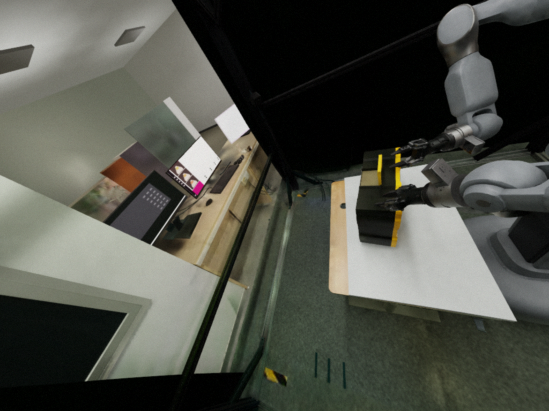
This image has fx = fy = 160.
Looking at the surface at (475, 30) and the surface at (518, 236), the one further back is the surface at (518, 236).
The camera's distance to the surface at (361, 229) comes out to 30.0 inches.
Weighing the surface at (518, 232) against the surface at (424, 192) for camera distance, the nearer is the surface at (424, 192).
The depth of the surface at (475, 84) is 21.4 inches.
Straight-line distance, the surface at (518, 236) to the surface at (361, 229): 30.8 inches.
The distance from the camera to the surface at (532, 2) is 17.2 inches.
